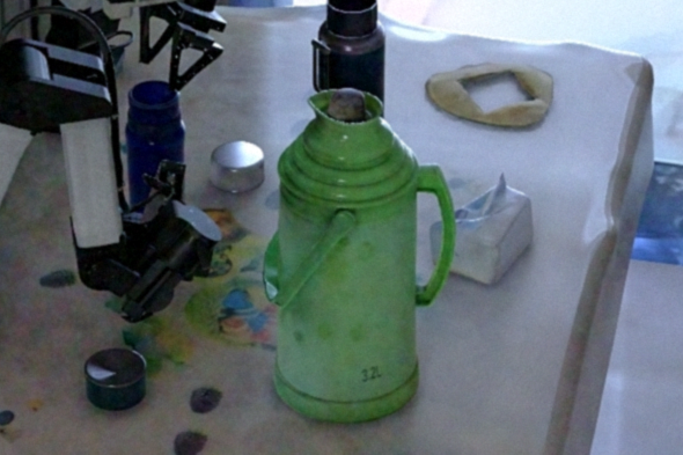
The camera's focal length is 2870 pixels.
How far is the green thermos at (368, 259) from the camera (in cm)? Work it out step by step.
Physical size ≈ 21.6 cm
Edges: (267, 245), (449, 271)
Apparent size = √((449 - 267)² + (271 - 245)²) = 184 px
Depth = focal length · physical size / apparent size = 2870 · 21.6 / 184 = 336.9 cm
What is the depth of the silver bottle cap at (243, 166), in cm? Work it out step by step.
Physical size ≈ 6.8 cm
Edges: (210, 166), (263, 166)
Apparent size = 263 - 210 = 53 px
Depth = focal length · physical size / apparent size = 2870 · 6.8 / 53 = 368.2 cm
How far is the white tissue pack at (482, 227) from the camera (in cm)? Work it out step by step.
Physical size ≈ 9.3 cm
Edges: (461, 207), (515, 259)
Apparent size = √((515 - 461)² + (259 - 207)²) = 75 px
Depth = focal length · physical size / apparent size = 2870 · 9.3 / 75 = 355.9 cm
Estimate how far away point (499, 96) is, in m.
3.868
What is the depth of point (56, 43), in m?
3.775
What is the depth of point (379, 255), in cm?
315.9
